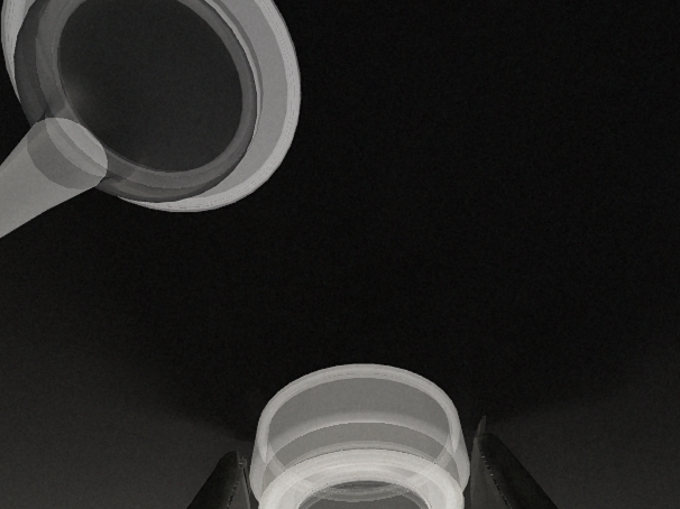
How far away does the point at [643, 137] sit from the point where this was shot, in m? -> It's about 0.070 metres away.
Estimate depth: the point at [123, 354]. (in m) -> Roughly 0.092 metres.
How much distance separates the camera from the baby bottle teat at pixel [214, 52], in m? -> Around 0.054 metres.
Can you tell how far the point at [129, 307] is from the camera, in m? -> Roughly 0.086 metres from the viewpoint.
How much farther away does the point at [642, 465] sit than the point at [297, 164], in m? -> 0.039 metres more distance.
